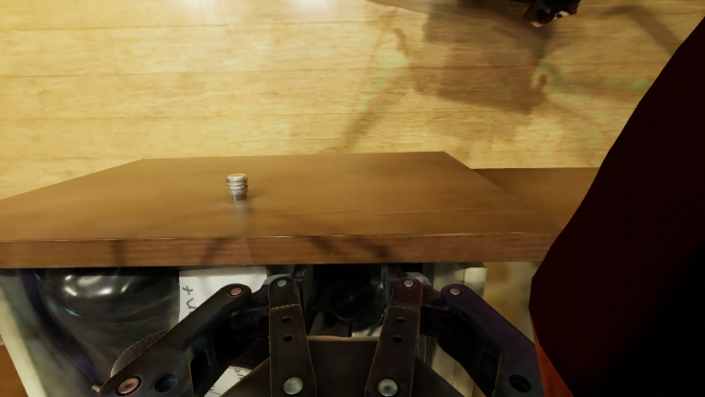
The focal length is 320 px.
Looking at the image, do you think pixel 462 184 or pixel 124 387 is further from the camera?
pixel 462 184

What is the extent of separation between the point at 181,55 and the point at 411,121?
769mm

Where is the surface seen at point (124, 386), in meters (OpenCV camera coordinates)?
(-0.064, 0.053, 0.090)

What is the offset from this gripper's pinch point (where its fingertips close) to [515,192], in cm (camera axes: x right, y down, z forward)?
(14.6, -4.0, 9.3)

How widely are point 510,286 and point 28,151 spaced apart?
1.538 metres

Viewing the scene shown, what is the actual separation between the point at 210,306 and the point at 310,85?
0.998 m

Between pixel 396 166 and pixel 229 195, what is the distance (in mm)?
145

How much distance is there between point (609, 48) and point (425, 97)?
0.578 m

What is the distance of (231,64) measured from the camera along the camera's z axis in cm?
101.4

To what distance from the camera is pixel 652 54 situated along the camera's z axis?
38.85 inches

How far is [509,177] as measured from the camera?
327 millimetres

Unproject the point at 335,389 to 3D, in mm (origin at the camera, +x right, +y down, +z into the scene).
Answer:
(-5, 55, 91)

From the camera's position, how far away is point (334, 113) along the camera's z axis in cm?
105.7

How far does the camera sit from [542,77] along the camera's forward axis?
3.321 feet

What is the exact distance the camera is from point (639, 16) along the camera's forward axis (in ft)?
3.131

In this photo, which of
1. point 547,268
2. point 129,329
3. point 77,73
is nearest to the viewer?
point 547,268

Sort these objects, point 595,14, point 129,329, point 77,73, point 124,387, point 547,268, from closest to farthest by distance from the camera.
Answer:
point 547,268
point 124,387
point 129,329
point 595,14
point 77,73

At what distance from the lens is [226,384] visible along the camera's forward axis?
0.238 meters

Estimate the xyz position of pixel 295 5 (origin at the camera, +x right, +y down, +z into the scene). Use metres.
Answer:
(-0.173, -0.581, 0.959)

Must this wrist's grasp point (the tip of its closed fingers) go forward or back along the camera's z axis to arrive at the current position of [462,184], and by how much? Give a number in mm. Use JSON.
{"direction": "forward", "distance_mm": 42}

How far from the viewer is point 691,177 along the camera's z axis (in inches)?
0.57

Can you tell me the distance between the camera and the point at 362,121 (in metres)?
1.064

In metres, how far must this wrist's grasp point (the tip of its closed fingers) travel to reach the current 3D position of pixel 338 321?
0.129

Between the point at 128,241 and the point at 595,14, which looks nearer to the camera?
the point at 128,241

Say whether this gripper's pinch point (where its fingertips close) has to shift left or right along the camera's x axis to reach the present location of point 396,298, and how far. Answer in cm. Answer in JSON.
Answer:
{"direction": "right", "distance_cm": 2.1}

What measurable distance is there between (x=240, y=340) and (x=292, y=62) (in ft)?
3.328

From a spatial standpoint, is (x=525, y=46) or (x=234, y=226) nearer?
(x=234, y=226)
